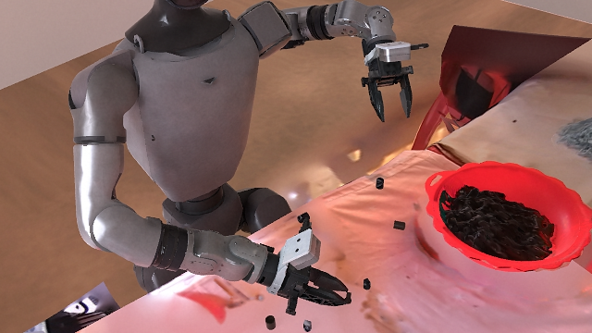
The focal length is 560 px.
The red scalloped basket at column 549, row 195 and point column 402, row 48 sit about 36.5 cm from each other.
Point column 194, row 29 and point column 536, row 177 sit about 63.5 cm from each other.
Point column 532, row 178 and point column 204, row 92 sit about 59.2 cm from each other.
